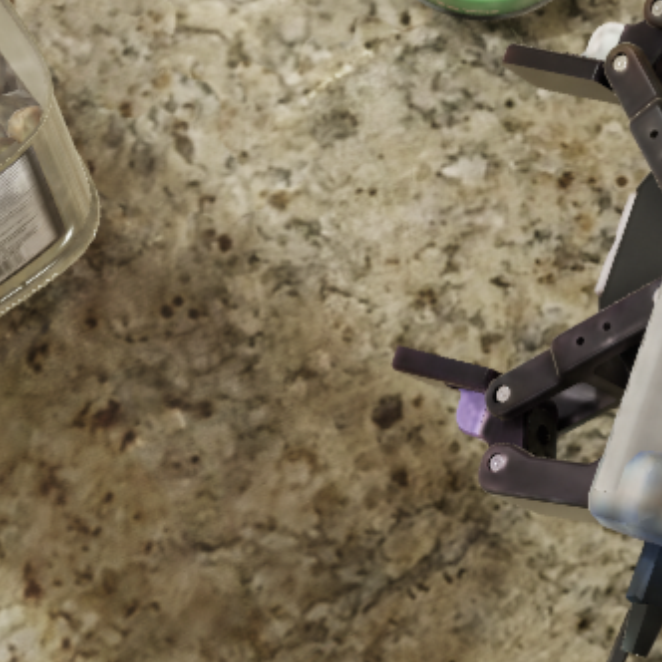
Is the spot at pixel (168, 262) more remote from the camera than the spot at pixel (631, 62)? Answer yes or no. yes
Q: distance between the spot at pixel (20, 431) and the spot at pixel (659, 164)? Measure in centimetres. 24.2 centimeters
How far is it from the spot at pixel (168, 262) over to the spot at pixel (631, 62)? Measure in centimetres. 19.2 centimeters
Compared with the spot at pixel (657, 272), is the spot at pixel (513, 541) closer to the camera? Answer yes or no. no
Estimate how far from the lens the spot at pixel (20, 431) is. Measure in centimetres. 94.0 centimeters
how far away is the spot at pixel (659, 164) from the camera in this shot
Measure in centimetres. 80.3 centimeters
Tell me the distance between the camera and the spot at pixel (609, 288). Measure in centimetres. 81.0 centimeters
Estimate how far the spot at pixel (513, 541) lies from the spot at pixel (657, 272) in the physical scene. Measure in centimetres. 15.0 centimeters
